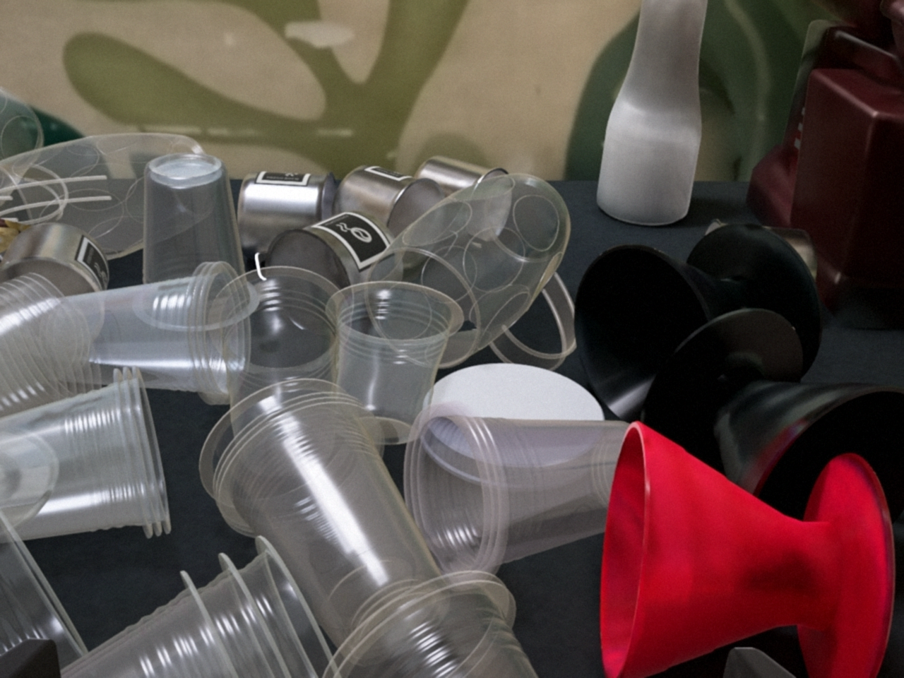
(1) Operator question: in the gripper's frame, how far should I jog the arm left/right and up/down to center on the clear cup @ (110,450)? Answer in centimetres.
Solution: left 11.6, then down 11.0
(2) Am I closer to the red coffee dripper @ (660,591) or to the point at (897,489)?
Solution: red coffee dripper @ (660,591)
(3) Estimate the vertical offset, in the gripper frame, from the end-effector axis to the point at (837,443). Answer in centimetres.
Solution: down 13.1
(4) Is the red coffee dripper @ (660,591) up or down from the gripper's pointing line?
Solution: down
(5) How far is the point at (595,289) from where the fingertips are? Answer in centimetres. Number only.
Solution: 39.0
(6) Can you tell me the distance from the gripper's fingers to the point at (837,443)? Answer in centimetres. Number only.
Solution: 34.1
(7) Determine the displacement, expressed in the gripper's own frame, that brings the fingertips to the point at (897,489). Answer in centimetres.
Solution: right 18.9, then down 14.2, then forward 24.8
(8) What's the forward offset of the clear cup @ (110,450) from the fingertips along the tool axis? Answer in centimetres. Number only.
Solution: 23.0
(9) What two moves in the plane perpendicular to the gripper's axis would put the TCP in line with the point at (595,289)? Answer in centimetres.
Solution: right 8.2, then down 10.4
